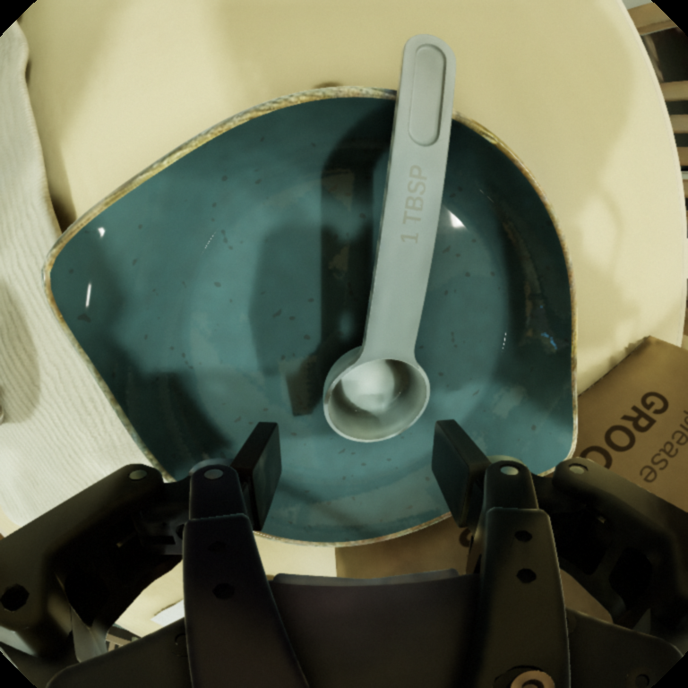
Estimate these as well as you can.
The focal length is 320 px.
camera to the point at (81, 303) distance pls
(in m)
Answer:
That's 0.070 m.
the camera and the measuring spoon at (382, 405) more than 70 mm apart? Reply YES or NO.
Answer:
YES.
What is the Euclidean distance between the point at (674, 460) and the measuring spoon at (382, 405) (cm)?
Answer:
That's roughly 17.7 cm.
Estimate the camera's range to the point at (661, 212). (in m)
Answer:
Close to 0.143 m.
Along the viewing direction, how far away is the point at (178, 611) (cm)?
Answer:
It's roughly 19.9 cm from the lens.
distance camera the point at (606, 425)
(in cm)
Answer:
The camera is 14.8 cm from the point at (606, 425).
